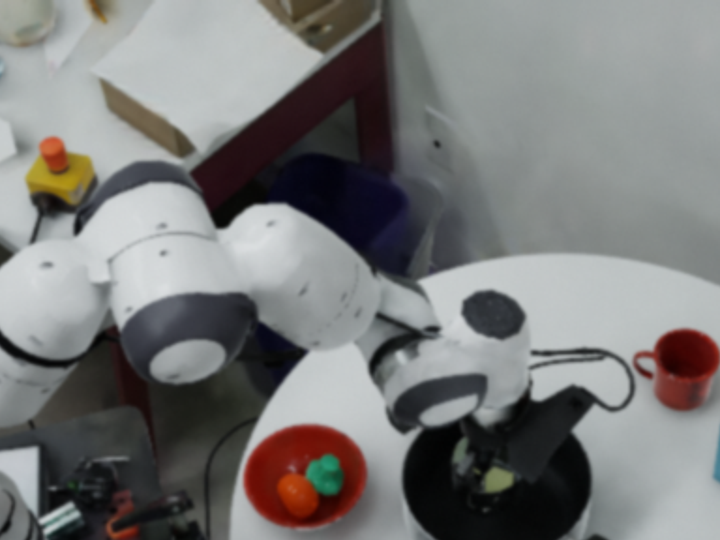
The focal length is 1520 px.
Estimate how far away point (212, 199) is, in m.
2.541
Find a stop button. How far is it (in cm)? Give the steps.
Location: (70, 171)
Endpoints: (41, 209), (75, 153)
Apparent size = sqrt((75 - 41)^2 + (209 - 153)^2) = 66 px
Physical size: about 10.3 cm
Distance = focal length * physical size / apparent size = 1520 * 10.3 / 66 = 237.2 cm
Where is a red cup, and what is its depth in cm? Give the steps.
Location: (692, 364)
Endpoints: (652, 391), (716, 344)
Apparent size = sqrt((716 - 652)^2 + (391 - 344)^2) = 79 px
Physical size: about 11.0 cm
Distance = focal length * physical size / apparent size = 1520 * 11.0 / 79 = 211.6 cm
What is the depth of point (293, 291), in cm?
139.2
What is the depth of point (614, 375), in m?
2.150
